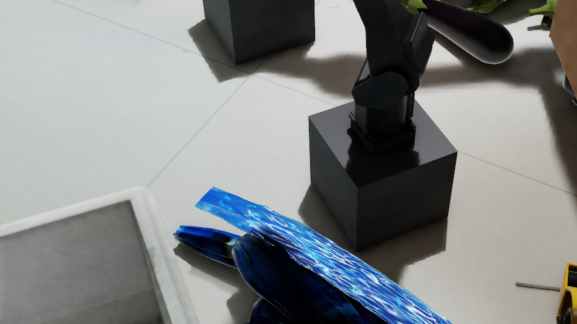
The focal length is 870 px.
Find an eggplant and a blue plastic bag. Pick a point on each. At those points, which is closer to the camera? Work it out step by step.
Eggplant: at (460, 30), depth ≈ 137.1 cm
Blue plastic bag: at (406, 308), depth ≈ 100.1 cm
Compare the depths: 100.1 < 137.1
Closer to the camera: blue plastic bag
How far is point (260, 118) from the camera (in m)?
1.307
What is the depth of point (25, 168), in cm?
124.0
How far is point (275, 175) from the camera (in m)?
1.230
